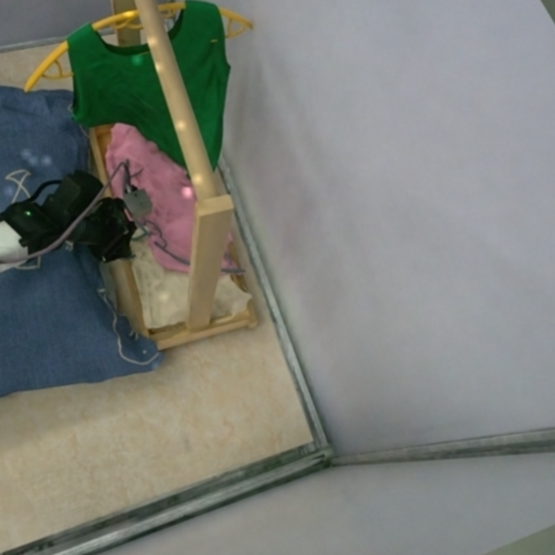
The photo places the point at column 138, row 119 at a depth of 1.215 m.
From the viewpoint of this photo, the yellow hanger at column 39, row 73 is 0.899 m away.
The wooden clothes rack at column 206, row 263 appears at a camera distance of 0.833 m.
